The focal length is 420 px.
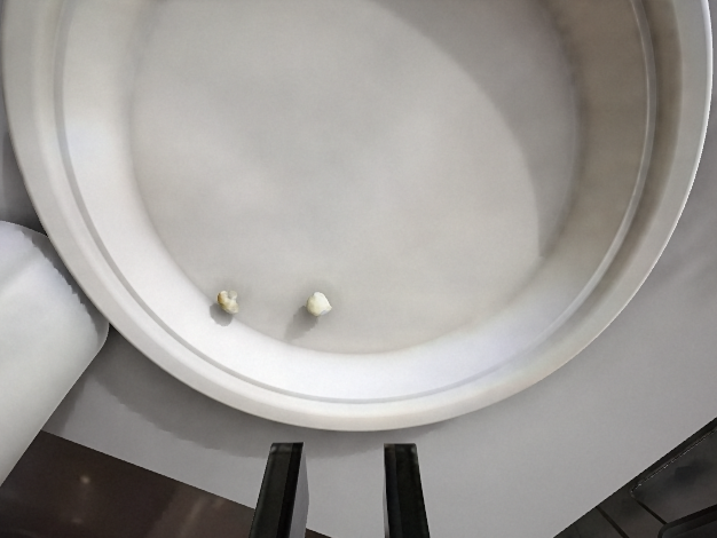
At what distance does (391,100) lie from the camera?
0.144 metres

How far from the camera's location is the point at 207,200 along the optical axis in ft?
0.521

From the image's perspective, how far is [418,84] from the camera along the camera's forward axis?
5.59 inches

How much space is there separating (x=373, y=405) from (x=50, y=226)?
0.143 m

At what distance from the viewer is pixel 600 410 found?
211 mm

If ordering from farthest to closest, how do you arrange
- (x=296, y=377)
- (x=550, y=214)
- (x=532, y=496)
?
(x=532, y=496) → (x=296, y=377) → (x=550, y=214)

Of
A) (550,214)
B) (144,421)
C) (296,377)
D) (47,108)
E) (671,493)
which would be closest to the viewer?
(47,108)

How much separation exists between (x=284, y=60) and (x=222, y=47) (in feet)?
0.066

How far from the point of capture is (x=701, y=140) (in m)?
0.131

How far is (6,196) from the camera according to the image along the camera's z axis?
15.9 cm

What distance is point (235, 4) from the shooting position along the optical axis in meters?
0.131

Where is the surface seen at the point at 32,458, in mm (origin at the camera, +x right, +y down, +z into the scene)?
(-984, 572, 1264)

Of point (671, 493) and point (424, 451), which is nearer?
point (424, 451)

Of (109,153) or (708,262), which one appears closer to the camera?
(109,153)

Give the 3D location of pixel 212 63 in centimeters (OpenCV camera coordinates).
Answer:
(-4.8, -6.8, 13.8)

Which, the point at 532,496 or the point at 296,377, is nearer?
the point at 296,377

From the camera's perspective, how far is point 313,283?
0.175 m

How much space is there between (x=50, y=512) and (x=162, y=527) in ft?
1.167

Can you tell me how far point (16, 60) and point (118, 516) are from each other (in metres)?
1.697

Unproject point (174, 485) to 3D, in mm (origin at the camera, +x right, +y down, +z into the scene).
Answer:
(-583, 688, 1327)

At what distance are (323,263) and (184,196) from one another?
0.192 ft

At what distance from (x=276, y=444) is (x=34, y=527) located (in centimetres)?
188.7

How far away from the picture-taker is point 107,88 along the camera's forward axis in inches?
5.42
